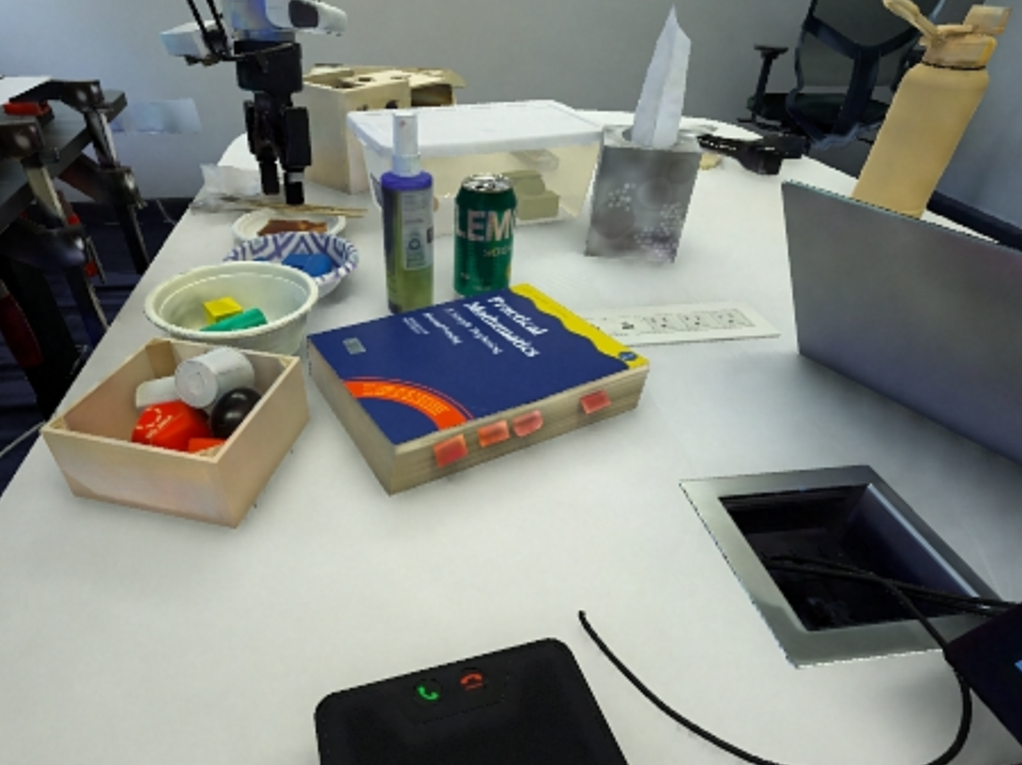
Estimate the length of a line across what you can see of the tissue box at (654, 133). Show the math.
Actual size ≈ 11.7 cm
Endpoints: (604, 125), (697, 140)
Size in the image = √((697 - 604)² + (140 - 125)²) = 94 px
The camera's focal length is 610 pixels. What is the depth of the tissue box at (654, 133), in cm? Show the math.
Distance = focal length × actual size / size in the image = 610 × 11.7 / 94 = 75.9 cm
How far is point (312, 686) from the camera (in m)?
0.339
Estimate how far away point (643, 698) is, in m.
0.337
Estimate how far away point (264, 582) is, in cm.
39.3
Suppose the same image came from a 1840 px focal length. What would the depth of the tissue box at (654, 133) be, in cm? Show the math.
Distance = focal length × actual size / size in the image = 1840 × 11.7 / 94 = 229.0 cm
